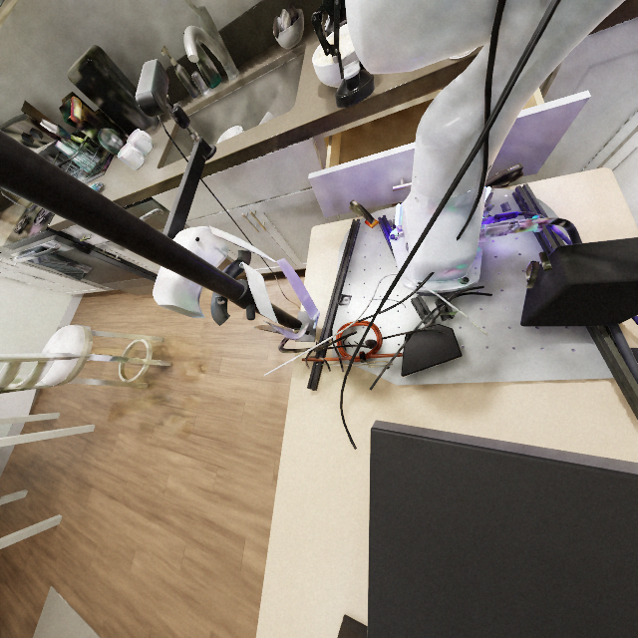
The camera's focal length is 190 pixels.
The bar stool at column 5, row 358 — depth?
The depth is 102.6 centimeters.
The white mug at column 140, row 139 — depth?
The depth is 93.8 centimeters.
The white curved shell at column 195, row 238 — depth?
The depth is 33.3 centimeters.
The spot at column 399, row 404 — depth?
The depth is 41.1 centimeters.
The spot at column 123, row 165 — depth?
The depth is 107.0 centimeters.
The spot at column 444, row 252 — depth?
The depth is 34.8 centimeters.
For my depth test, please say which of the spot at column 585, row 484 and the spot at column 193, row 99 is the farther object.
The farther one is the spot at column 193, row 99.
